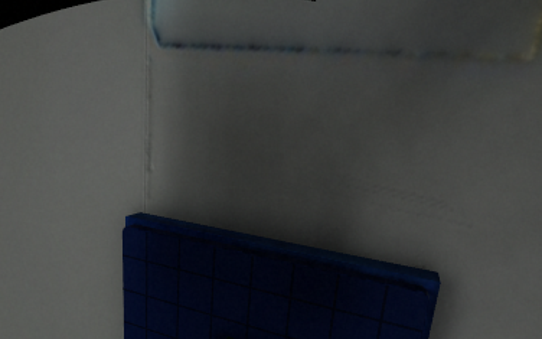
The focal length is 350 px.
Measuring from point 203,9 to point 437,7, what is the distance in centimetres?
8.2

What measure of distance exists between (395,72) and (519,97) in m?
0.037

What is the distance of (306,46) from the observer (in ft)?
0.424

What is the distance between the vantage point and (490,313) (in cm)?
11.1

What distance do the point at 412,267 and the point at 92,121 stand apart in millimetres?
151

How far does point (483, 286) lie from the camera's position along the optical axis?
0.112 m

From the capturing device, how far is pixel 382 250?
12.3 centimetres

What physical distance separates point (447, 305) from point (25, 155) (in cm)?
20.9

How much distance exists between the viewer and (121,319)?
6.79 inches

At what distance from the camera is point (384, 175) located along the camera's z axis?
0.399 feet

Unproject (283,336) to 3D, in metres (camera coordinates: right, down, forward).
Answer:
(0.005, 0.064, 0.124)

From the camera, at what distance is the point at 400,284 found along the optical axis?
0.358 feet

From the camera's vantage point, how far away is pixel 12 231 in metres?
0.197

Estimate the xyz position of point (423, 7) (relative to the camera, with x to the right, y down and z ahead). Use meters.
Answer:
(0.047, -0.048, 0.115)

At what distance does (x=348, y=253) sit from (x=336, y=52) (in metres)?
0.071

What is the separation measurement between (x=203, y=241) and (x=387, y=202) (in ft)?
0.232

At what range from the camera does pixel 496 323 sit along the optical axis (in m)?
0.111

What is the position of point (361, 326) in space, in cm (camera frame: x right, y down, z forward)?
(3.1, 5.5, 11.3)
